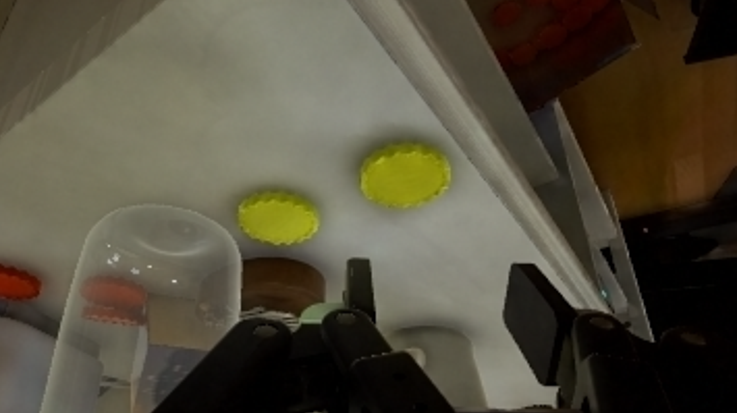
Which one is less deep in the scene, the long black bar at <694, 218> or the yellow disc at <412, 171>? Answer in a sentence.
Out of the long black bar at <694, 218> and the yellow disc at <412, 171>, closest to the camera is the yellow disc.

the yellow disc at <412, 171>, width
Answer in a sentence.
The width of the yellow disc at <412, 171> is 32 millimeters.

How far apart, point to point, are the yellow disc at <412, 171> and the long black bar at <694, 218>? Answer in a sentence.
The actual distance between the yellow disc at <412, 171> and the long black bar at <694, 218> is close to 1394 millimeters.

